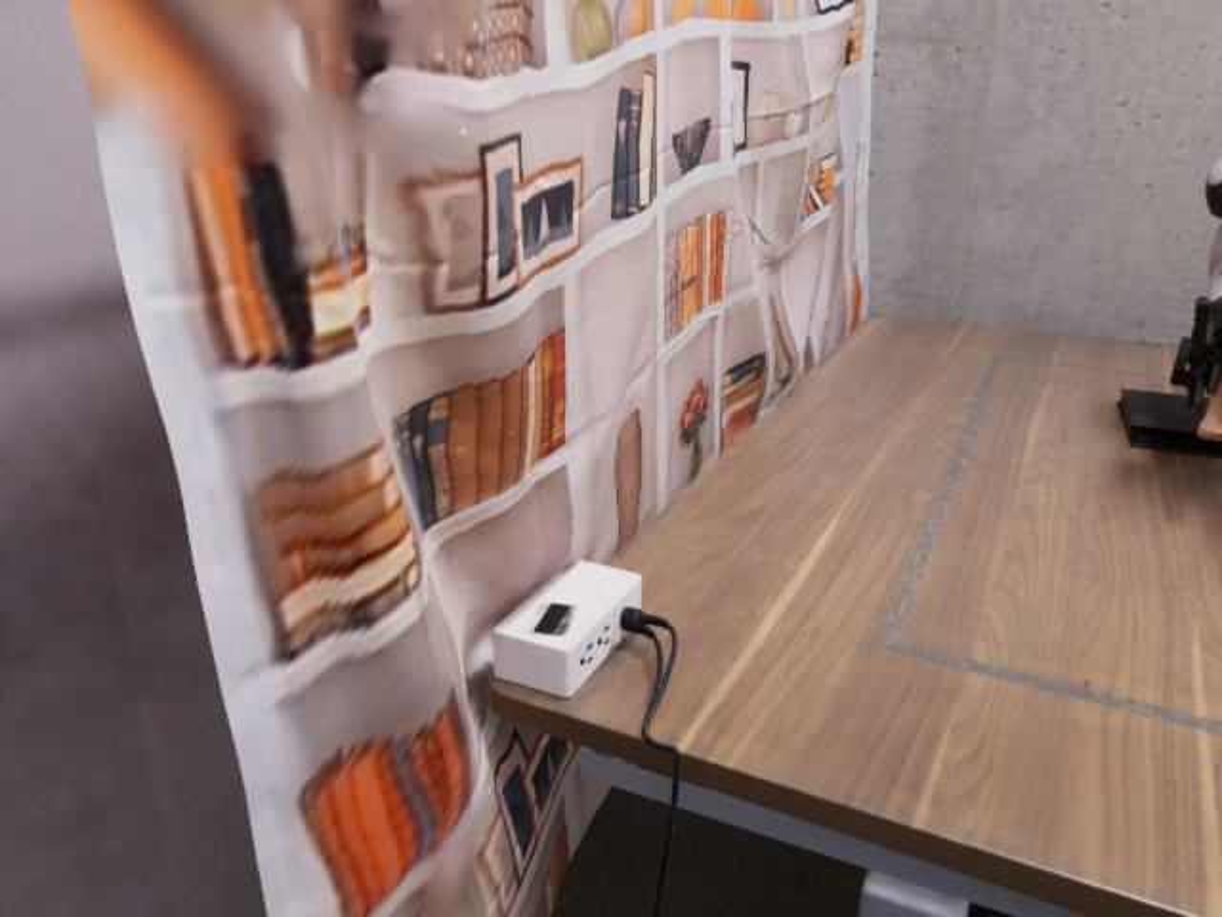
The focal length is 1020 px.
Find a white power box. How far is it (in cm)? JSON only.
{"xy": [541, 658], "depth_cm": 79.0}
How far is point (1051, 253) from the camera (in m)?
1.88
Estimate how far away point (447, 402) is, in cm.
70.6
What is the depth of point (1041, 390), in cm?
157.8
